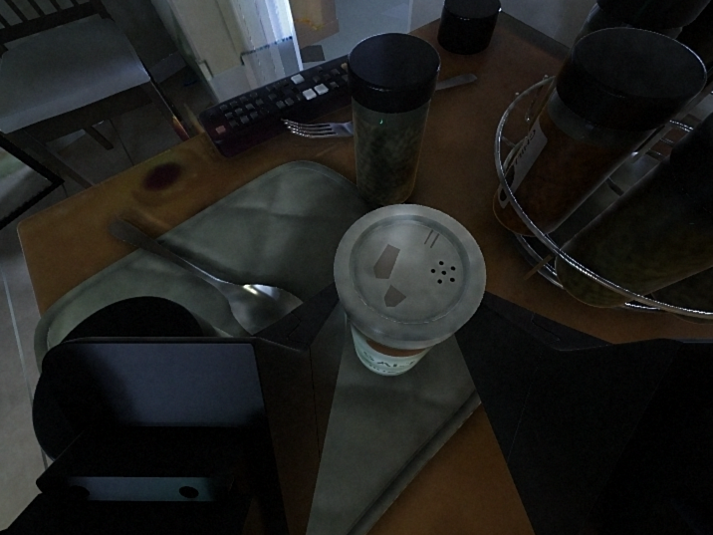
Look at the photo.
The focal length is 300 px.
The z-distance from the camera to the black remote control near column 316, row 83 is 0.243 m.
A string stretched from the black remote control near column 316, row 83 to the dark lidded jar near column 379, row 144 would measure 0.123 m.
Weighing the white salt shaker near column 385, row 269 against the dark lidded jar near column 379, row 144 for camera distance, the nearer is the white salt shaker.
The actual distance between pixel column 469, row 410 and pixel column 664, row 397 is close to 0.127 m.
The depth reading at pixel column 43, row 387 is 0.080 m.
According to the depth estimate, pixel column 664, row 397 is 0.039 m from the camera.
